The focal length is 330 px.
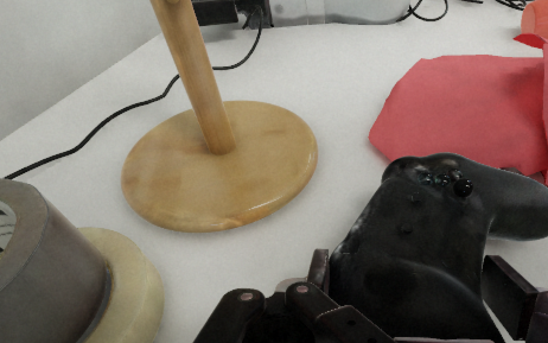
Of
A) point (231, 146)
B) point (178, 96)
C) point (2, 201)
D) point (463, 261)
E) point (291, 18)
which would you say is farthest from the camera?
point (291, 18)

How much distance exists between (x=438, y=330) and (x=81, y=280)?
171mm

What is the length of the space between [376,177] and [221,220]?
0.127 meters

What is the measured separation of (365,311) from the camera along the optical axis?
12.0 cm

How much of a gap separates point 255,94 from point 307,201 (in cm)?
17.8

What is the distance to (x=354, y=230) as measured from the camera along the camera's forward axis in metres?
0.153

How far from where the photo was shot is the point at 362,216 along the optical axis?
0.160 m

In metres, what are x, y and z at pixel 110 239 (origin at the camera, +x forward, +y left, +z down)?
(0.226, 0.098, 0.046)

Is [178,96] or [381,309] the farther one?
[178,96]

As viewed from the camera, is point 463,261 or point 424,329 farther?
point 463,261

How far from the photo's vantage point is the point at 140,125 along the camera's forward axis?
0.372 meters

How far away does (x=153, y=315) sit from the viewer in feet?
0.634

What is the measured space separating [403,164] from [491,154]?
10.3cm

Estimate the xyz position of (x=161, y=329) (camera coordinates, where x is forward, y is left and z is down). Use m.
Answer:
(0.197, 0.063, 0.094)

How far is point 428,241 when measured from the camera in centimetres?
14.1

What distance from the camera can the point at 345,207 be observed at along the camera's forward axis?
242 mm

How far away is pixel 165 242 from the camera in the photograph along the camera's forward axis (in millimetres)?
247
